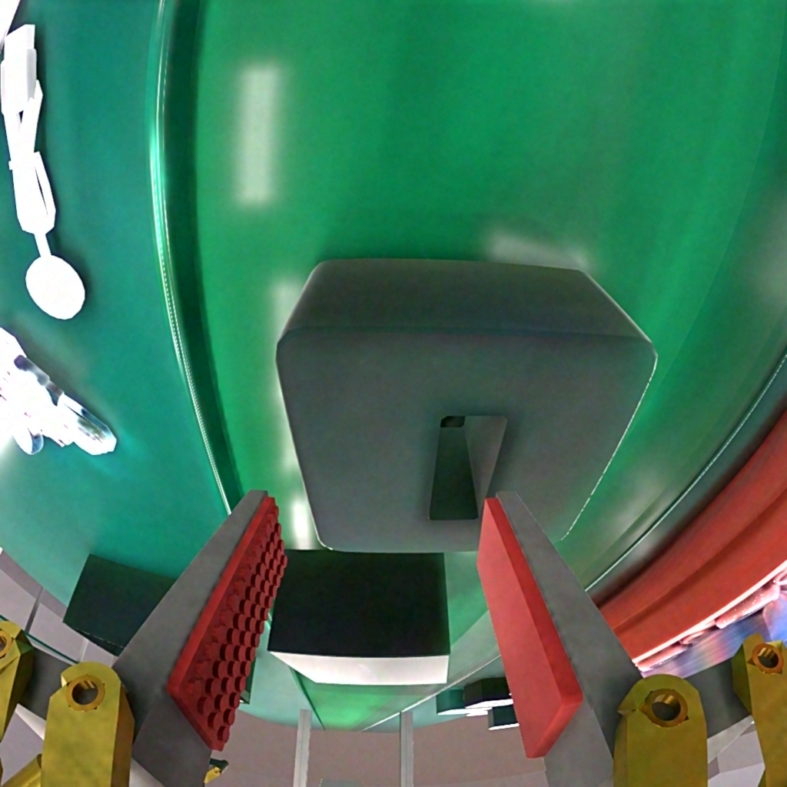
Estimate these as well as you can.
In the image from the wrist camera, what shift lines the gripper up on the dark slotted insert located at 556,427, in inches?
2.0 in to the right, 0.8 in up

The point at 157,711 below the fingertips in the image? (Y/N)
Y

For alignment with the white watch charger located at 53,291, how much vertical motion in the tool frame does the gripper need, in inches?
2.6 in up

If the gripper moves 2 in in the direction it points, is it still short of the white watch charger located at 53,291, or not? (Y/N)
N

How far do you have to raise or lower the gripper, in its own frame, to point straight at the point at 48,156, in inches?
4.6 in up

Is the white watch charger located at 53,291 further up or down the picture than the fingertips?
up

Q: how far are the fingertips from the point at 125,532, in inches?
9.7 in

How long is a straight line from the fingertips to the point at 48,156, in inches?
6.5 in

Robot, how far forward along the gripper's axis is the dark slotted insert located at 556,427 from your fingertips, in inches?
0.8 in

